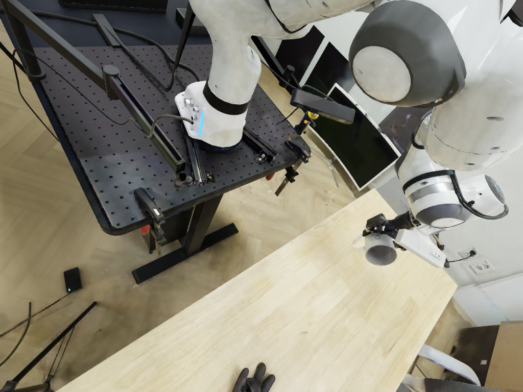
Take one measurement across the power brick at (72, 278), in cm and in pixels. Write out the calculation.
Actual size ≈ 9.9 cm
Endpoints: (70, 269), (75, 291)
Size in pixels = √((75 - 70)² + (291 - 269)²) = 23 px
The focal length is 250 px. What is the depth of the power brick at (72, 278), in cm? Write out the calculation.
Distance = focal length · actual size / size in pixels = 250 · 9.9 / 23 = 107.6 cm
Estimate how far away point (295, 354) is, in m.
0.679
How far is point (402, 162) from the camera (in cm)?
58.4
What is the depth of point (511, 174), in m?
1.511
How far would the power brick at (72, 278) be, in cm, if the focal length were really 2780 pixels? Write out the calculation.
Distance = focal length · actual size / size in pixels = 2780 · 9.9 / 23 = 1196.6 cm
